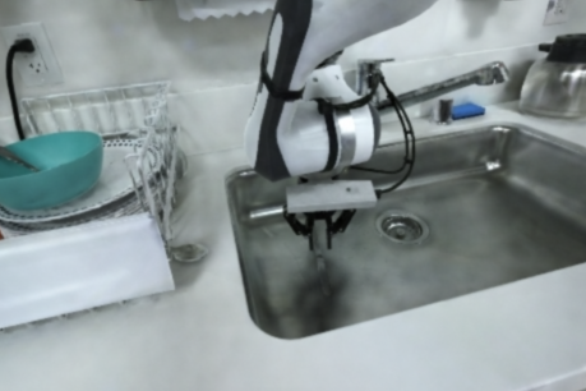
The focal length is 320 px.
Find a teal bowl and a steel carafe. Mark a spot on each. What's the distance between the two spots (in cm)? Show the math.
Teal bowl: pixel (47, 188), depth ≈ 43.6 cm
Steel carafe: pixel (563, 81), depth ≈ 73.4 cm
Offset in the image plane ≈ 99.2 cm
Depth offset = 73.4 − 43.6 = 29.8 cm
Total distance = √(offset in the image plane² + depth offset²) = √(99.2² + 29.8²) = 103.6 cm
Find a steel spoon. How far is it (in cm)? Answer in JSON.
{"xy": [188, 249], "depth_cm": 48.2}
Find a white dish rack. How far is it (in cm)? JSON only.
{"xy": [97, 272], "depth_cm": 35.1}
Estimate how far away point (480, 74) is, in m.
0.61
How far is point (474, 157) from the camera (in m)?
0.84
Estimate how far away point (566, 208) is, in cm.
68.6
